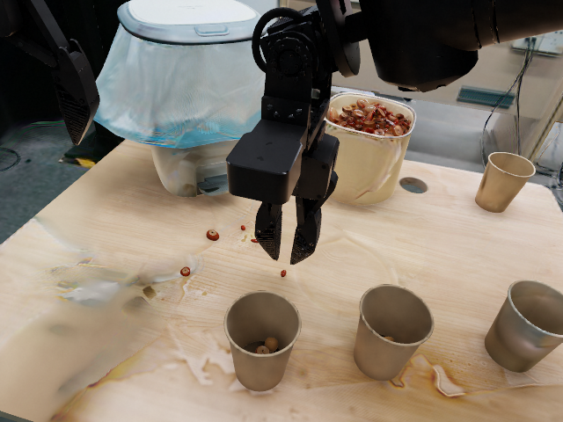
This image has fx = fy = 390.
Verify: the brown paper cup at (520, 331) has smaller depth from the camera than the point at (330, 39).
No
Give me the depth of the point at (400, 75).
About 287 millimetres
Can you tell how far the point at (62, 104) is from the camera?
About 349 millimetres
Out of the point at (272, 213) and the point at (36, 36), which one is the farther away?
The point at (272, 213)
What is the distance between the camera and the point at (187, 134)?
About 525 millimetres
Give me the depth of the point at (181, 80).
About 479 millimetres
